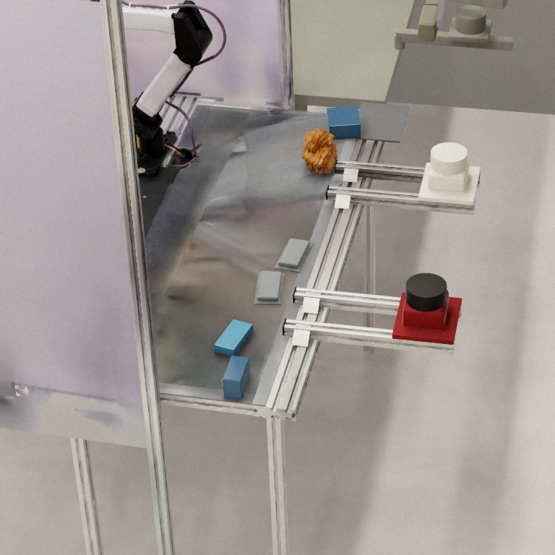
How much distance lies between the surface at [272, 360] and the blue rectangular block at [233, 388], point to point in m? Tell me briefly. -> ~0.15 metres
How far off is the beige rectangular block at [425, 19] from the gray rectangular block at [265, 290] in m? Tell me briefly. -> ~0.80 metres
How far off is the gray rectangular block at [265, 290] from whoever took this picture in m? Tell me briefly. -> The depth is 3.76 metres.
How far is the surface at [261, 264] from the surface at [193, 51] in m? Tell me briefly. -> roughly 0.54 metres
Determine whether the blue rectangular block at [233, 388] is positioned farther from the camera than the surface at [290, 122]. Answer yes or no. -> no
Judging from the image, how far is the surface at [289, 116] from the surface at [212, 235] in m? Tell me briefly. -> My estimate is 0.56 metres.
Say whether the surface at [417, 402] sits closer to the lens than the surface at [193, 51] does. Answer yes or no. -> no
